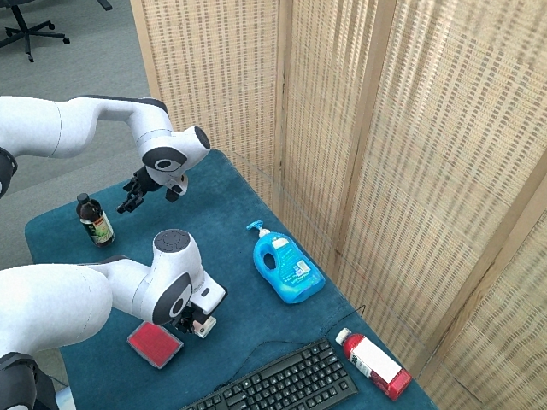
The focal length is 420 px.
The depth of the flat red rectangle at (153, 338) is 108 centimetres.
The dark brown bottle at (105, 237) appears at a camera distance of 125 centimetres.
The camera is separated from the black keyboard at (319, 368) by 101 centimetres.
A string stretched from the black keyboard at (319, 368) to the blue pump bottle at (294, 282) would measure 22 centimetres.
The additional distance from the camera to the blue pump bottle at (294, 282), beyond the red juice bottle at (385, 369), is 15 centimetres.
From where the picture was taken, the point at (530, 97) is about 78 centimetres away.
